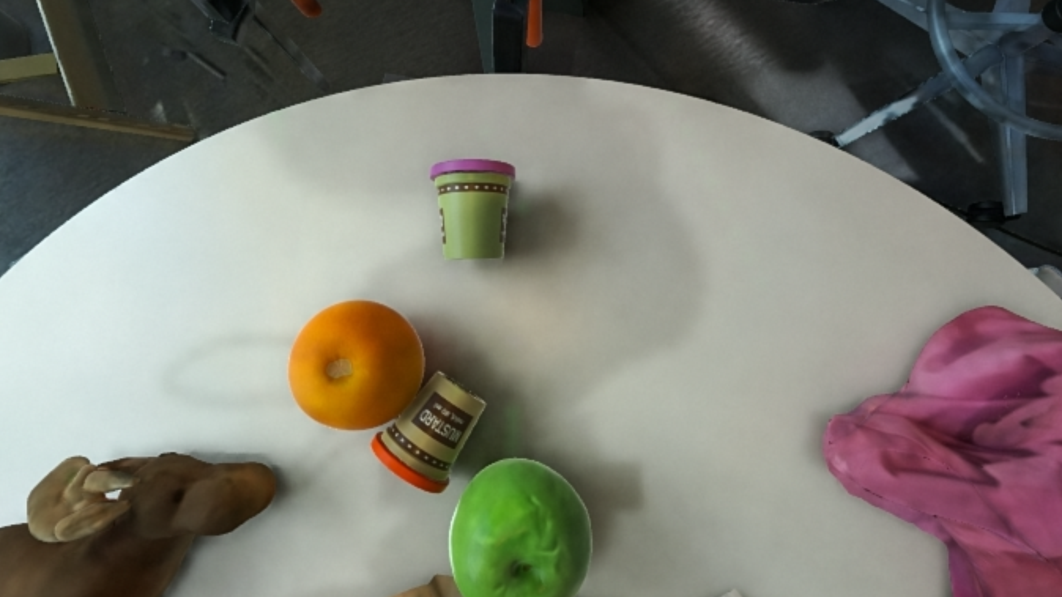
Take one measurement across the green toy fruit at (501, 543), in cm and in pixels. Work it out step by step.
True span ≈ 7.3 cm
Edges: (449, 543), (592, 543)
Apparent span = 592 - 449 = 143 px
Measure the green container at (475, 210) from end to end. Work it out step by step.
True span ≈ 4.8 cm
Edges: (472, 171), (472, 258)
Apparent span = 258 - 171 = 87 px
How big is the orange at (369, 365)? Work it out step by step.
True span ≈ 7.2 cm
Edges: (288, 365), (423, 365)
Apparent span = 423 - 288 = 135 px
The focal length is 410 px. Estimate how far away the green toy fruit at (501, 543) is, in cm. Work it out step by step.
Distance = focal length * true span / apparent span = 410 * 7.3 / 143 = 20.9 cm
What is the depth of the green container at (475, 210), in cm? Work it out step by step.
Distance = focal length * true span / apparent span = 410 * 4.8 / 87 = 22.6 cm
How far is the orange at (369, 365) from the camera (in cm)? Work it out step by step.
Distance = focal length * true span / apparent span = 410 * 7.2 / 135 = 21.9 cm
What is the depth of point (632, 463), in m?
0.261
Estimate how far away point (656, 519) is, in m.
0.258
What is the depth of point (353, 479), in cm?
26.9
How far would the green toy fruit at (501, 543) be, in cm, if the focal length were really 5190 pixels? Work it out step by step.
Distance = focal length * true span / apparent span = 5190 * 7.3 / 143 = 264.9 cm
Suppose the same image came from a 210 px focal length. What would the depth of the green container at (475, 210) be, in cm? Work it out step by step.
Distance = focal length * true span / apparent span = 210 * 4.8 / 87 = 11.6 cm
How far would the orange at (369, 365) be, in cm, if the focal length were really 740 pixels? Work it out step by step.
Distance = focal length * true span / apparent span = 740 * 7.2 / 135 = 39.5 cm
